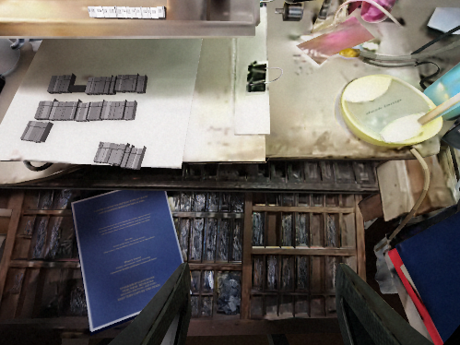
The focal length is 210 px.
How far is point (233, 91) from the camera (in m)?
0.274
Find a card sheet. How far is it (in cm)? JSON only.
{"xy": [171, 94], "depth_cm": 26.6}
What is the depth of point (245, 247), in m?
0.506
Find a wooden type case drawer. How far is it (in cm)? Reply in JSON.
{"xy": [321, 309], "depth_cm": 50.6}
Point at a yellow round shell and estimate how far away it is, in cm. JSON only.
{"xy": [400, 118], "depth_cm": 34.6}
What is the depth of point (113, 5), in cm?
14.7
